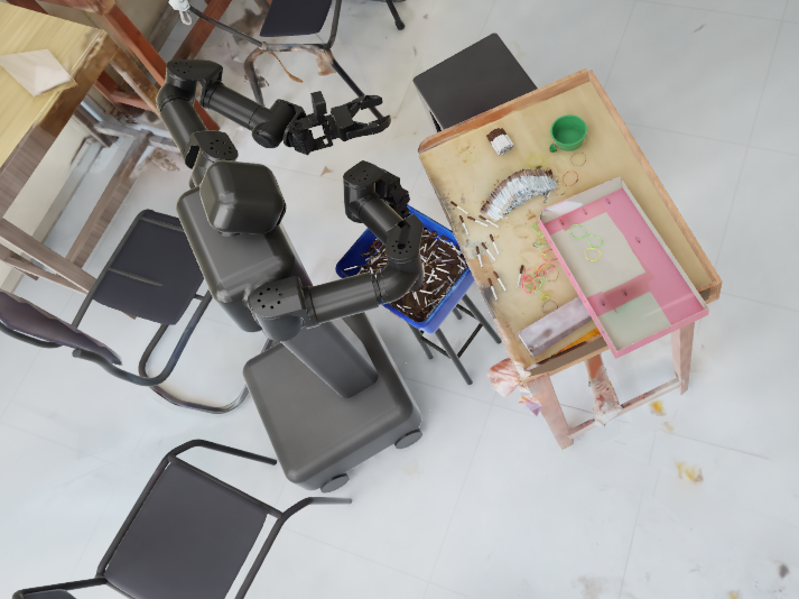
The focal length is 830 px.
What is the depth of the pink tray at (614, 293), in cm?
214.1
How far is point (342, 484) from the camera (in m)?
2.79
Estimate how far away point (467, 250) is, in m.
2.19
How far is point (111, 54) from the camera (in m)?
2.77
